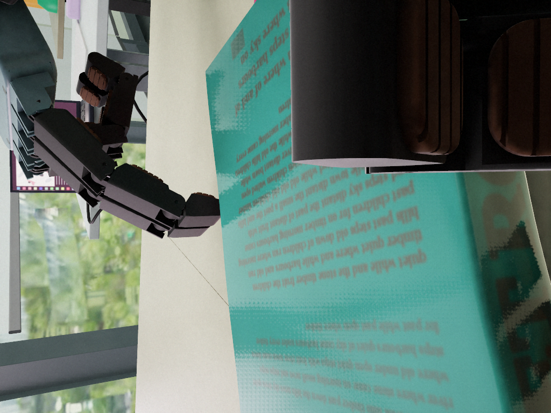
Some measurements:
the light purple block at <75, 13> z-depth:
143.6cm
distant one of pixel <239, 64>, pixel <167, 81>:
pixel <167, 81>
further back: pixel <251, 239> or pixel <542, 361>:
pixel <251, 239>
pixel <485, 28> depth (from camera):
6.3cm
more remote of pixel <165, 9> and pixel <520, 83>:
pixel <165, 9>
